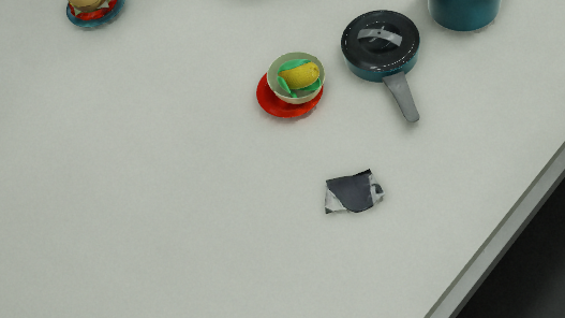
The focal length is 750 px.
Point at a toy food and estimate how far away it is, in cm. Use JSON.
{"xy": [299, 71], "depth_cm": 101.9}
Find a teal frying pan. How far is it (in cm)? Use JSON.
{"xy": [395, 86], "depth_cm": 103.5}
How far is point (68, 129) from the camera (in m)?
1.094
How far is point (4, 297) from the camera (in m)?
0.958
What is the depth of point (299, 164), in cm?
101.0
